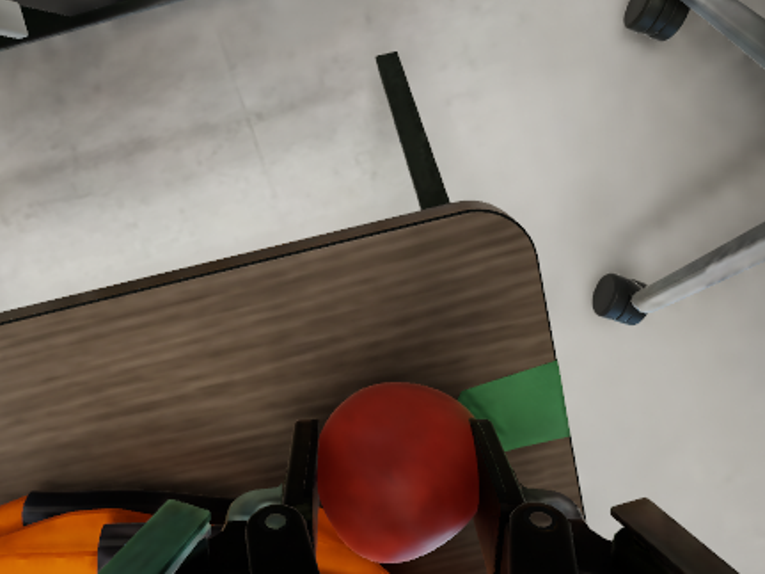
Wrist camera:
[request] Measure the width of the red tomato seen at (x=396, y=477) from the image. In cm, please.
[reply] 3.9 centimeters.
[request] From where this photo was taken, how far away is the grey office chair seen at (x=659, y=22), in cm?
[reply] 74.5 centimeters.
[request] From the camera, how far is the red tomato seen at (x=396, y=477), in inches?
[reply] 5.6 inches.
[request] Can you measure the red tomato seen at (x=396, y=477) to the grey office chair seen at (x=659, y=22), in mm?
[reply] 767 millimeters.
